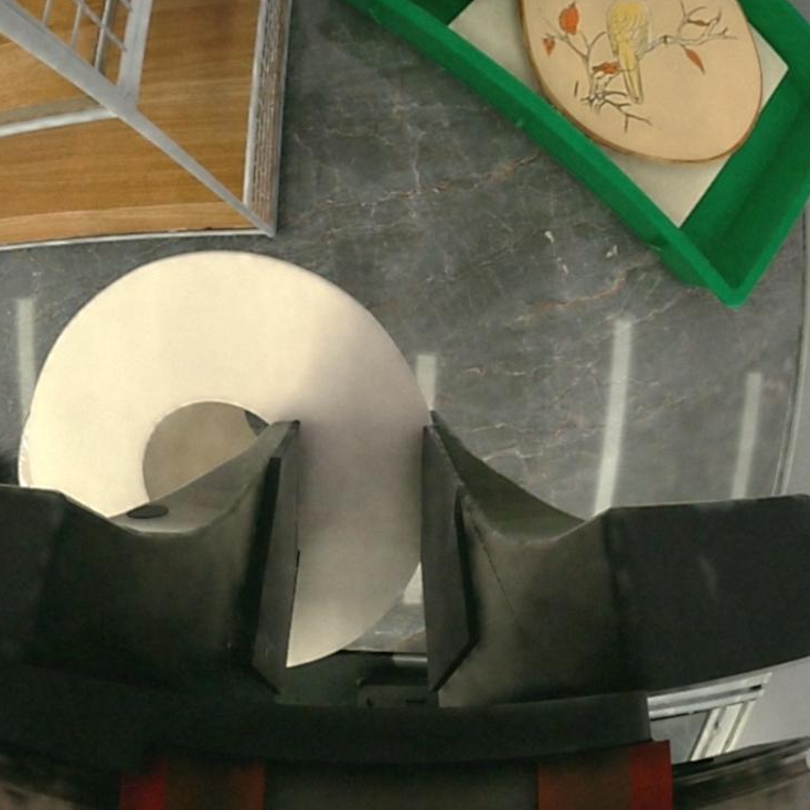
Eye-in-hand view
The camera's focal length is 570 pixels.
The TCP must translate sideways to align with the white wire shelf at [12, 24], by 60 millimetres to the left.
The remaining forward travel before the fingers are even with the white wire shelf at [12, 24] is 9 millimetres.
